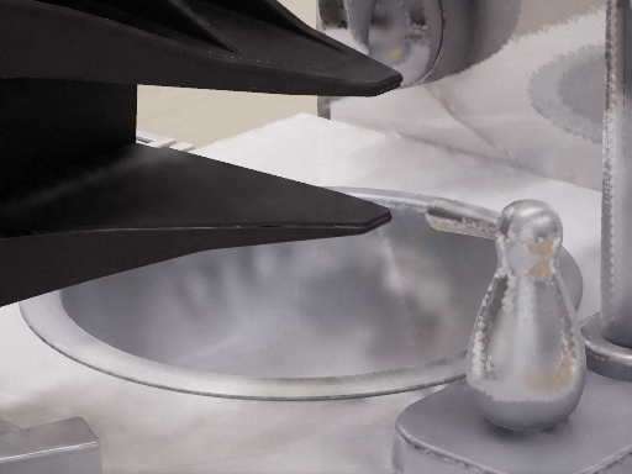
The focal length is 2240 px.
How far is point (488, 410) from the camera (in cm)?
52.0
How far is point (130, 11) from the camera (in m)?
0.516
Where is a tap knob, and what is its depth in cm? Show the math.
Position in the image: (533, 324)
Edges: (492, 216), (545, 428)
Size in pixels = sqrt((545 - 492)^2 + (428 - 216)^2) = 219 px
Physical size: about 5.1 cm
Distance from the camera = focal length * physical size / size in pixels = 2240 * 5.1 / 219 = 52.2 cm
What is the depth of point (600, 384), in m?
0.547
